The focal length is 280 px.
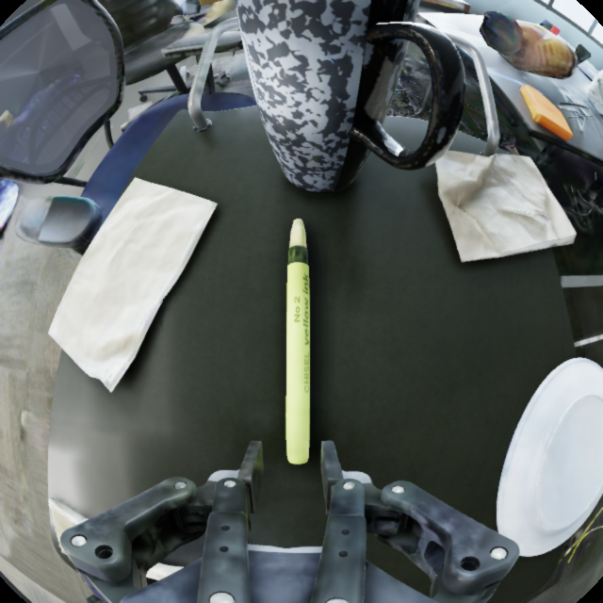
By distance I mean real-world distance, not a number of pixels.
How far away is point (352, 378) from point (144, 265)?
6.70 inches

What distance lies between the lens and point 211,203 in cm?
19.8

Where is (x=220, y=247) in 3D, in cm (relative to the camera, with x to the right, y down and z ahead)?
(-5.8, -3.9, 19.4)

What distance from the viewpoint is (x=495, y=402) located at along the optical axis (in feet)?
0.521

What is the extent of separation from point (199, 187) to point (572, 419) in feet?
1.204

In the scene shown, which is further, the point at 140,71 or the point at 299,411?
the point at 140,71

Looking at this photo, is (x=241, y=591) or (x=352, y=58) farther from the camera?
(x=352, y=58)

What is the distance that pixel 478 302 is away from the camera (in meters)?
0.179

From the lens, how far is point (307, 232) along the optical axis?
19.5 cm

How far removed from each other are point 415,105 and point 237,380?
1.637 metres

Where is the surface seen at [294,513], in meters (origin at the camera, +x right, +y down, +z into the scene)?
(-0.005, 0.135, 0.145)

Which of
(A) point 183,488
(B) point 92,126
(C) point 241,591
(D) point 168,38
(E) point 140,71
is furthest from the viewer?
(D) point 168,38

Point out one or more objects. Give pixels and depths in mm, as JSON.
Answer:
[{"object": "crumpled paper towel", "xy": [512, 214], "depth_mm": 187}, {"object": "yellow green highlighter", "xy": [297, 352], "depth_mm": 159}]

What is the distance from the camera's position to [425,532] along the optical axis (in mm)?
64

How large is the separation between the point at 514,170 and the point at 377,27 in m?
0.235

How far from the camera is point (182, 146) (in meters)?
0.225

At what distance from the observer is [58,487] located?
0.463 ft

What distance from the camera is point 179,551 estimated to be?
0.133 metres
